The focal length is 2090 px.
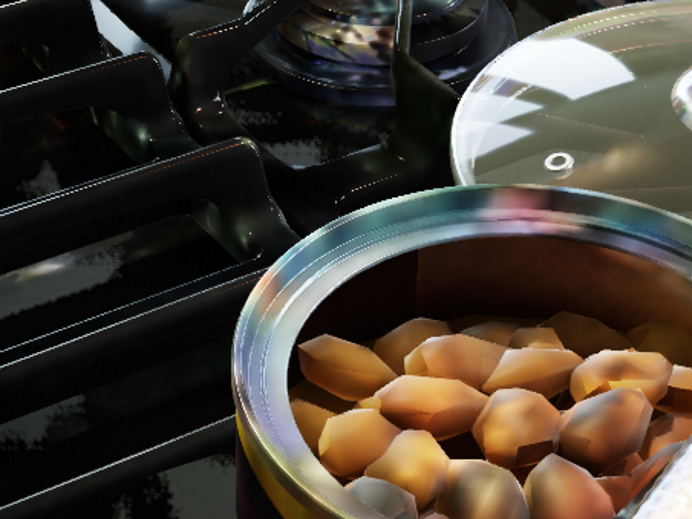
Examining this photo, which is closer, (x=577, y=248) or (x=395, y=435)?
(x=395, y=435)

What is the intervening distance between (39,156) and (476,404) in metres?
0.470

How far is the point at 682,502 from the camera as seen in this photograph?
251 millimetres

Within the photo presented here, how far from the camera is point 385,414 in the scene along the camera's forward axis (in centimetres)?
29.0

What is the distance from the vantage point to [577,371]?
30.0 centimetres

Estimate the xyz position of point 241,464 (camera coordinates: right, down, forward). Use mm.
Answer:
(-14, 28, 283)

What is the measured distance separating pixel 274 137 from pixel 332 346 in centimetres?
45.1

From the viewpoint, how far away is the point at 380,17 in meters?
0.775

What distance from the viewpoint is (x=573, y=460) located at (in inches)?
11.13

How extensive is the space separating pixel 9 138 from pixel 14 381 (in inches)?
8.22

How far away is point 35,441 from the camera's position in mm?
618

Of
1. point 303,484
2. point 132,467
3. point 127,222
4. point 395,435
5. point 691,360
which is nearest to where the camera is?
point 303,484

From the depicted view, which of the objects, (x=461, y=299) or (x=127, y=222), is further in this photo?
(x=127, y=222)

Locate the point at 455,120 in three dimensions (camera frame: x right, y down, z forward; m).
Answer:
(0.033, -0.042, 0.636)

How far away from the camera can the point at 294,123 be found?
76.3 cm

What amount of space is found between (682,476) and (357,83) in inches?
20.88

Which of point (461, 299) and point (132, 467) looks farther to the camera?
point (132, 467)

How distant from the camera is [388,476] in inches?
11.00

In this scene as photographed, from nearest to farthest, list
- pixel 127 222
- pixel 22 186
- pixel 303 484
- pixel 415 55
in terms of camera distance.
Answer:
pixel 303 484 < pixel 127 222 < pixel 22 186 < pixel 415 55

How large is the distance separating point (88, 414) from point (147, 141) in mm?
112

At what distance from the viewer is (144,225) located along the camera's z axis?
681 millimetres

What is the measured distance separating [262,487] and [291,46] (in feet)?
1.755

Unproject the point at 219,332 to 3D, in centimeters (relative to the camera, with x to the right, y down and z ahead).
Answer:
(-3.8, 2.2, 63.1)
